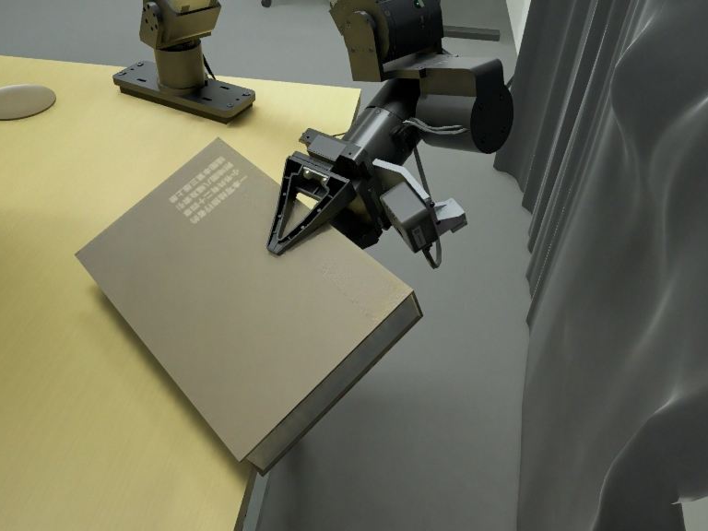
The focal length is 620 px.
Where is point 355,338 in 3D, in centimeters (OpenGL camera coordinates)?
(0.1, -5.1, -43.4)

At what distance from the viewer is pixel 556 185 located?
1.538 meters

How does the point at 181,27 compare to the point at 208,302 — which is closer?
the point at 208,302

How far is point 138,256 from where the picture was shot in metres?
0.534

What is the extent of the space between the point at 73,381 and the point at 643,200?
77.0cm

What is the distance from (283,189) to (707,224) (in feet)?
1.392

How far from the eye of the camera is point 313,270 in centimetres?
47.5

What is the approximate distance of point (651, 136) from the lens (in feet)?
2.706

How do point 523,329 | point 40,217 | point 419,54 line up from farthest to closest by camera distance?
point 523,329, point 40,217, point 419,54

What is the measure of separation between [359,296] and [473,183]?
5.666ft

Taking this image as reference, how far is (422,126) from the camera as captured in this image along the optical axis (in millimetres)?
489

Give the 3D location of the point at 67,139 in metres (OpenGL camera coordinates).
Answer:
(-0.358, 0.157, -0.777)

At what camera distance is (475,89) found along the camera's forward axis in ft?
1.539

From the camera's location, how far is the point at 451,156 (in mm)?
2235

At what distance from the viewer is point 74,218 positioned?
2.154 ft

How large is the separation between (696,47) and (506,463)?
0.871m

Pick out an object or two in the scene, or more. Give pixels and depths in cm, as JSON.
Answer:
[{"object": "coaster", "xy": [40, 100], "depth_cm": 84.3}, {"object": "thick book", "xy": [301, 323], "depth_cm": 45.3}]

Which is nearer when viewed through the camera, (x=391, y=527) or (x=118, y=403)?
(x=118, y=403)
